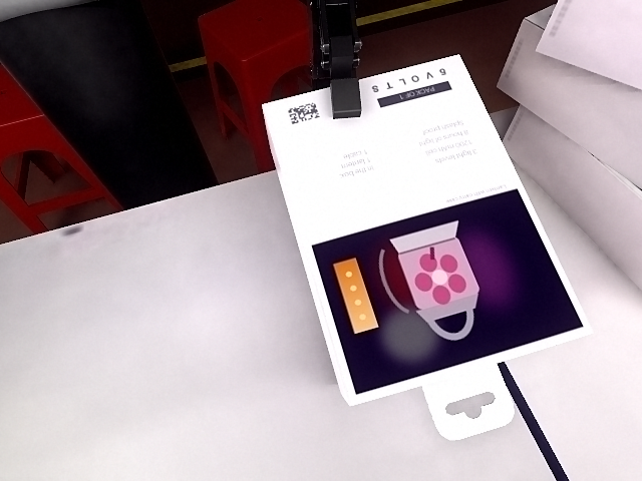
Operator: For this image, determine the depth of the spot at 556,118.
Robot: Looks like 0.256 metres.
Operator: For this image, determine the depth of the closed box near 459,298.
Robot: Looks like 0.181 metres.
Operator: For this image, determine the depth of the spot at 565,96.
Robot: Looks like 0.243 metres.
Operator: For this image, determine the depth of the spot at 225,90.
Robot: Looks like 1.314 metres.
